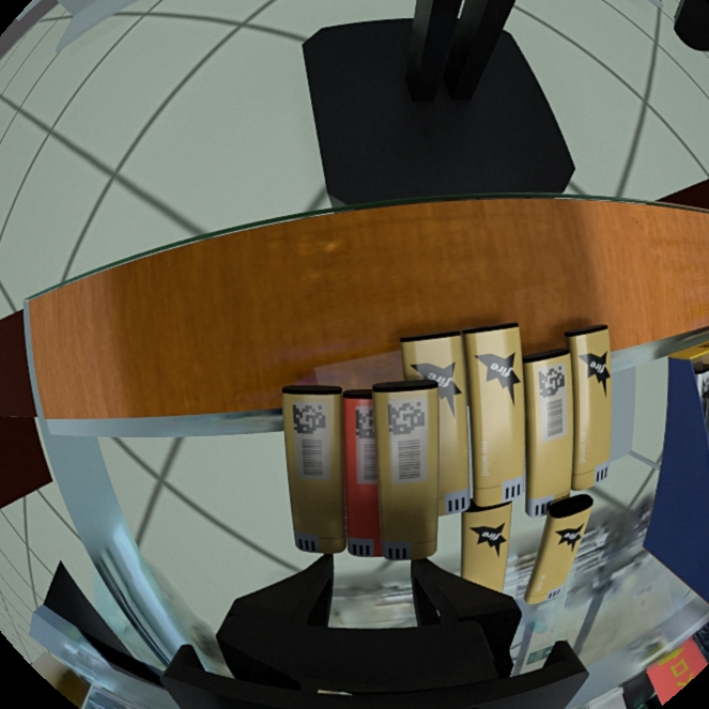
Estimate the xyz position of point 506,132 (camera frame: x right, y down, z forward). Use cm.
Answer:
(34.8, -50.9, 57.0)

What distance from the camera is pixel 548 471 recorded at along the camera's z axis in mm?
125

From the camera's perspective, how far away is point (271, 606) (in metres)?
0.07

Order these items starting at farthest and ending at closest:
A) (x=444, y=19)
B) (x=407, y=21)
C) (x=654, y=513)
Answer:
(x=407, y=21), (x=444, y=19), (x=654, y=513)

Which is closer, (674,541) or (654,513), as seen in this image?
(674,541)

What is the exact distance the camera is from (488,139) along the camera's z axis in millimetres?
576

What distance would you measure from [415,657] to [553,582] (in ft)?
0.44

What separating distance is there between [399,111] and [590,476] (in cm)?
75.5

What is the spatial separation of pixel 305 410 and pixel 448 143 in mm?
696

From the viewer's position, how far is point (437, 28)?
33.9cm

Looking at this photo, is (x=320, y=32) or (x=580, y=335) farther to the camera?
(x=320, y=32)

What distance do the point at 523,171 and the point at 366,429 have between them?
72.9cm

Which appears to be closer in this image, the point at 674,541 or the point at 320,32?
the point at 674,541

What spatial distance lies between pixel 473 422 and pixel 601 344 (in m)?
0.07

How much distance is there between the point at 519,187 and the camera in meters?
0.58

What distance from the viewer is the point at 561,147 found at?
563mm

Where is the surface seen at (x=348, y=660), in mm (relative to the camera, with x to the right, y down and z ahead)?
(-3, 76, 56)

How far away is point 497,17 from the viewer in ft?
0.97

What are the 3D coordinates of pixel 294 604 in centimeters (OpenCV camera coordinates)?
(-1.8, 7.4, 7.6)

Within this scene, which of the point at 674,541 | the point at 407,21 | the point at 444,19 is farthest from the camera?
the point at 407,21

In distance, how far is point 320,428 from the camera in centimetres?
12.8

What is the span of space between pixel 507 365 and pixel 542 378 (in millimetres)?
18

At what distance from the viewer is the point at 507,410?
0.404 feet
